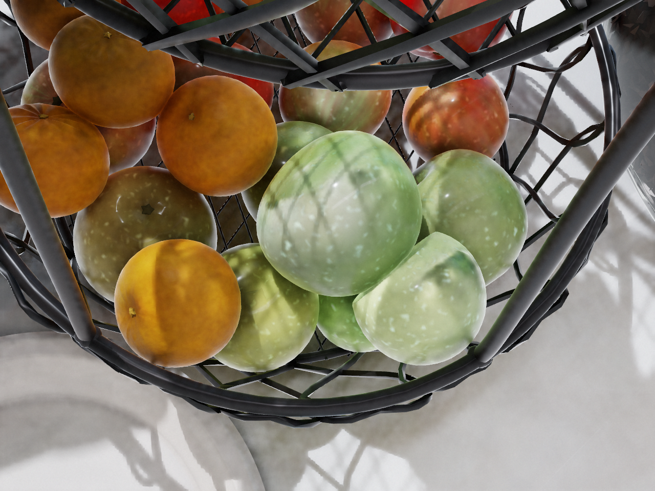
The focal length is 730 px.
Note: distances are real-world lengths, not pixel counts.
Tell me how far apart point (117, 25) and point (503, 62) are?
79 millimetres

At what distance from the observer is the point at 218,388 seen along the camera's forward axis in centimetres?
27.9

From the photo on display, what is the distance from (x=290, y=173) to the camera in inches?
11.90

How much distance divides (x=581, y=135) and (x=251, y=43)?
20.9 centimetres

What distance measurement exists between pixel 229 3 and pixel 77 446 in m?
0.304

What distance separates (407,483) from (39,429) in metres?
0.188

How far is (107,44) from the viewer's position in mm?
310

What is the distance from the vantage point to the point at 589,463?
1.271 ft

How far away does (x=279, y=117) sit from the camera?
0.441 m

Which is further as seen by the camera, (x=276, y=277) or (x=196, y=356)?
(x=276, y=277)

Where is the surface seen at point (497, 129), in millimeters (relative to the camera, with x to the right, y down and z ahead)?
(89, -61, 383)

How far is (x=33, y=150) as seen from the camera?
29.5 centimetres

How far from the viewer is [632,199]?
0.445m

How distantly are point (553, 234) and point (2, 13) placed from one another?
0.941ft

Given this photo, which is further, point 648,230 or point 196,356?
point 648,230

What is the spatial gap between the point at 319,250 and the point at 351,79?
0.146m

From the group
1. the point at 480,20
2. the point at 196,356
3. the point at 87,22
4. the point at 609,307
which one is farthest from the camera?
the point at 609,307

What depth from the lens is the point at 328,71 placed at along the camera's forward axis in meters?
0.136

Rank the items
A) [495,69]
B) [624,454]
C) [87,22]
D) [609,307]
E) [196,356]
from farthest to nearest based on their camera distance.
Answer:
[609,307] > [624,454] > [87,22] > [196,356] > [495,69]

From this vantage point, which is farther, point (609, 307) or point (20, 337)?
point (609, 307)

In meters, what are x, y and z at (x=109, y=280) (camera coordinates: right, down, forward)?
(-0.098, 0.015, 0.328)

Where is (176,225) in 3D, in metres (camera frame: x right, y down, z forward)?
(-0.068, -0.009, 0.327)

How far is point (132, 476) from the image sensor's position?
0.362m
